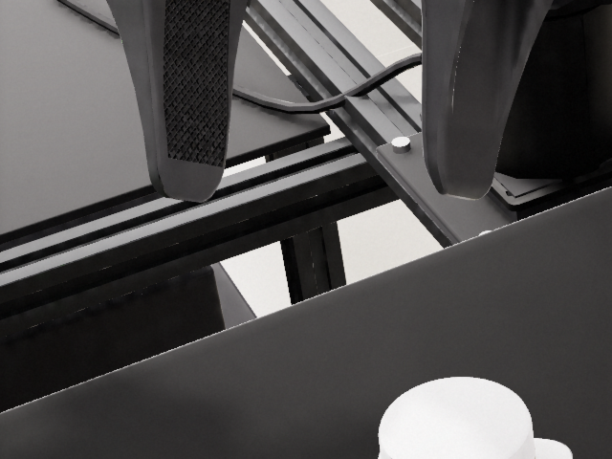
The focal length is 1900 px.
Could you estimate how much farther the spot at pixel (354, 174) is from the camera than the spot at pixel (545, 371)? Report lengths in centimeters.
27.7 centimetres
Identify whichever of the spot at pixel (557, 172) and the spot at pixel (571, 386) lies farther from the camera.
the spot at pixel (557, 172)
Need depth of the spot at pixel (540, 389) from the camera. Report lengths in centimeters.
70.0 centimetres
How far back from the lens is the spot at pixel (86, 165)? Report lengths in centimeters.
100.7 centimetres
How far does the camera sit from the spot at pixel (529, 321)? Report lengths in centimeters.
73.4 centimetres
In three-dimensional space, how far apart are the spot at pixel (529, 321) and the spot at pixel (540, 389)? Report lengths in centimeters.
4.1 centimetres
